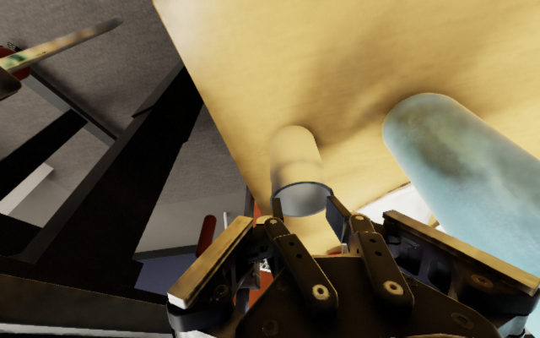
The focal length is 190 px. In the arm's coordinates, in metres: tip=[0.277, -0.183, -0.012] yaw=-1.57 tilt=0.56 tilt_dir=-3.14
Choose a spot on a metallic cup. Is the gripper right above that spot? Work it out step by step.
Metallic cup: pixel (309, 184)
Spot straight below the gripper: (295, 164)
Offset right in the picture ≈ 0.016 m
Offset up in the picture ≈ -0.021 m
Picture right, in the arm's axes = (cos(yaw), sin(yaw)) = (cos(-1.57), sin(-1.57)) = (0.001, -1.000)
Picture up, in the arm's axes = (-sin(yaw), cos(yaw)) = (1.000, 0.001)
Move = offset right * picture right + offset up * picture up = 0.016 * (0.001, -1.000) + (-0.021) * (1.000, 0.001) = (-0.021, -0.016) m
Target = tip + move = (0.277, -0.183) + (-0.021, -0.016) = (0.256, -0.199) m
Distance to move = sqrt((-0.021)^2 + (-0.016)^2) = 0.026 m
Lined up (within 0.02 m)? 0.026 >= 0.02, so no
